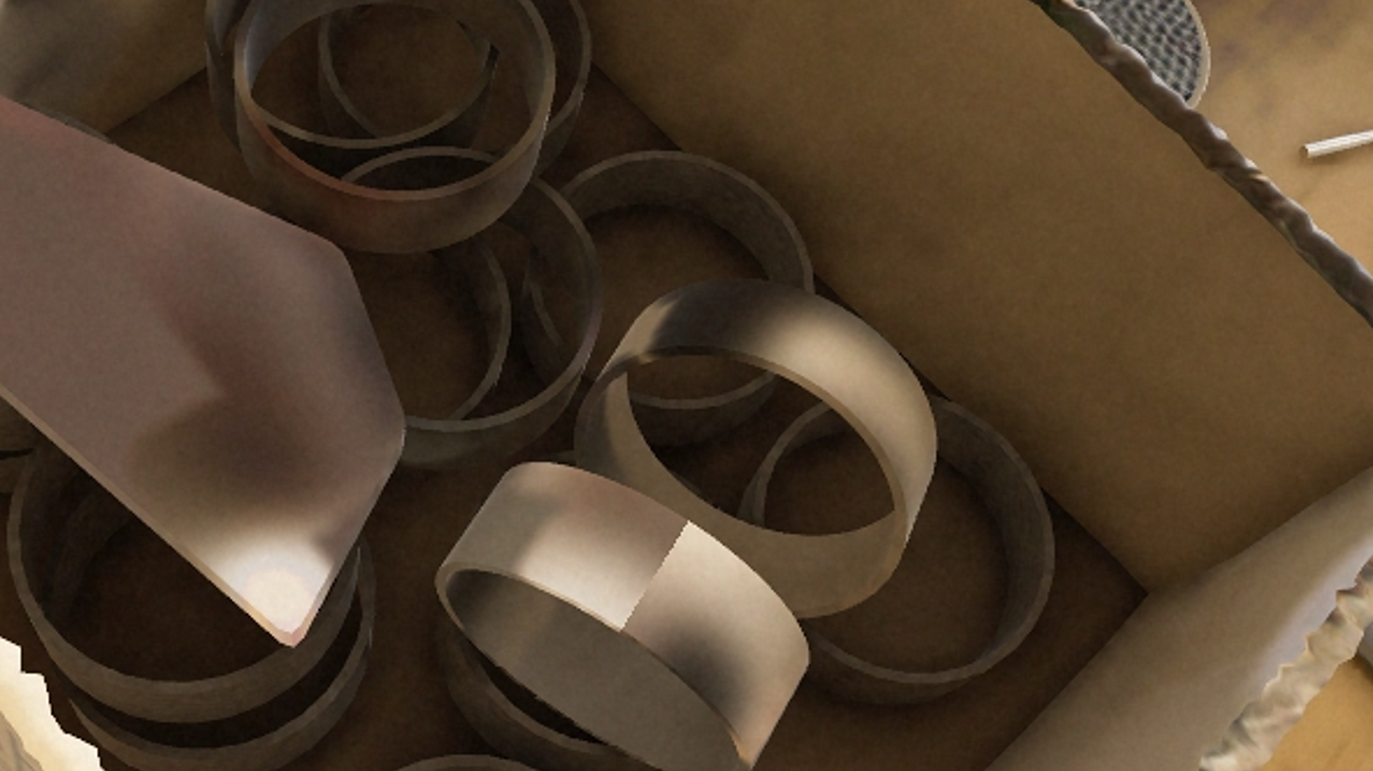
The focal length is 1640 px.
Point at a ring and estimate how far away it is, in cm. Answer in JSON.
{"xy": [800, 319], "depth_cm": 37.5}
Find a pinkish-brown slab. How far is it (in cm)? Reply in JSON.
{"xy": [80, 291], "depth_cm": 37.7}
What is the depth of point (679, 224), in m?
0.515
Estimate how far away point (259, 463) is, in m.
0.372
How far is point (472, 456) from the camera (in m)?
0.426
